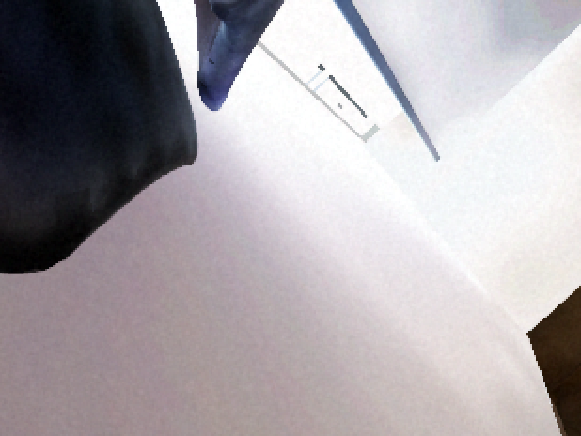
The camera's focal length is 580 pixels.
How far back from the lens is the spot at 251,4?
=> 9.9cm.
From this vantage point, how far off is the spot at 553,320?
=> 160.1cm.
From this vantage point, how far off is the spot at 27,115?
=> 5.2cm.
Give me the depth of the spot at 10,198.
=> 5.1cm.
How far do you reckon the spot at 10,198 is from the spot at 93,203?
=> 1.5cm.
How far off is the spot at 119,188 from whoever took this picture?
=> 7.2cm.
How far is it from the spot at 553,320 over to the spot at 104,61?
=> 176.3cm.
